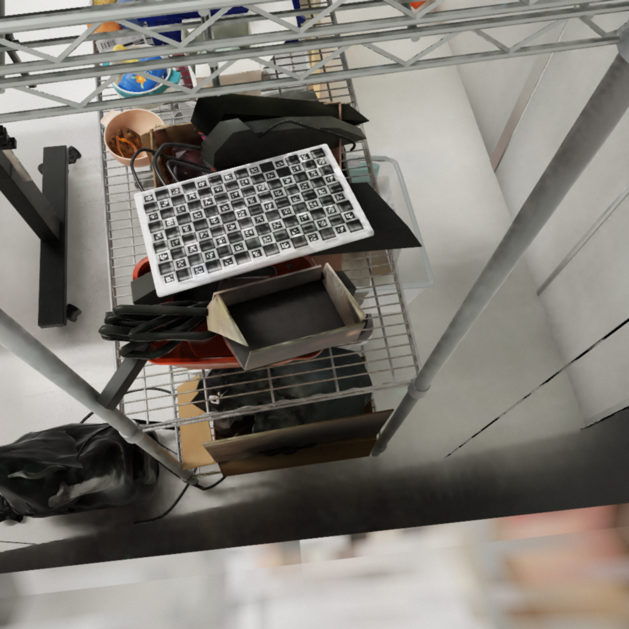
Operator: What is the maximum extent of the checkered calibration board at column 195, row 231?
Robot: 29.5 centimetres
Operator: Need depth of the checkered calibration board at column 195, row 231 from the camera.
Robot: 87.3 centimetres
